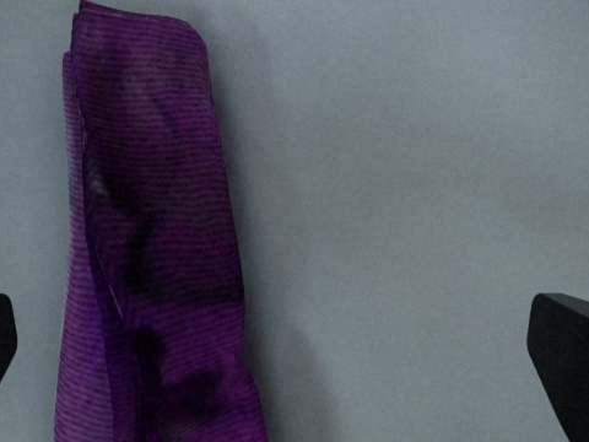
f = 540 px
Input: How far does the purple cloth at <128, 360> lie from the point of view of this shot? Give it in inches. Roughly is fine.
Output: 5 in
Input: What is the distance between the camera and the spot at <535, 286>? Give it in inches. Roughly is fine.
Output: 6 in
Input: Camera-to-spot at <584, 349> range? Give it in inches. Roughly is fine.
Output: 3 in
